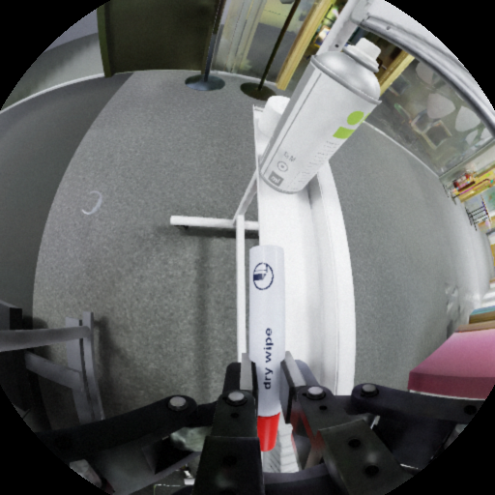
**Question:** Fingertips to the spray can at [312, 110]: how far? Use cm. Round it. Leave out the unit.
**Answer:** 18

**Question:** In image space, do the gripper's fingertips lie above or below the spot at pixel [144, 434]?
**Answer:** above

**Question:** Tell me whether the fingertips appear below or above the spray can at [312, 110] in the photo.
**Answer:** below

